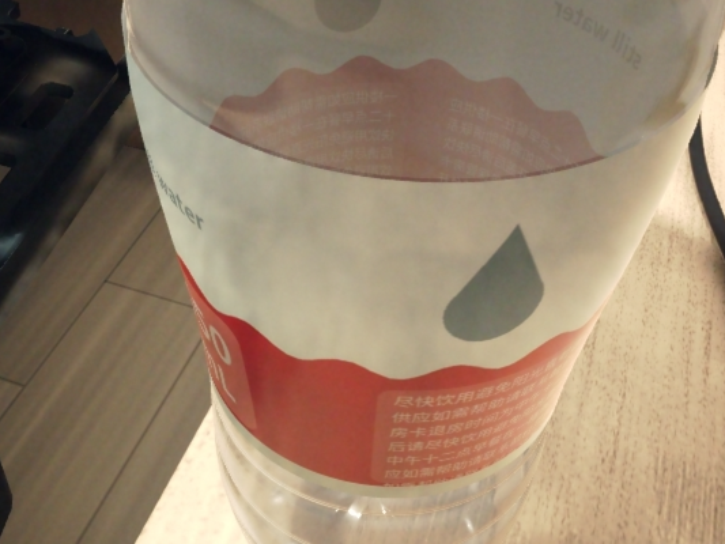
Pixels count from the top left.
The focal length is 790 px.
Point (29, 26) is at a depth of 11.8 in.
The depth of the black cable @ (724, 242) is 9.4 in.
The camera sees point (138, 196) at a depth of 53.7 in.
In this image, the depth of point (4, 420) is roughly 41.3 in.
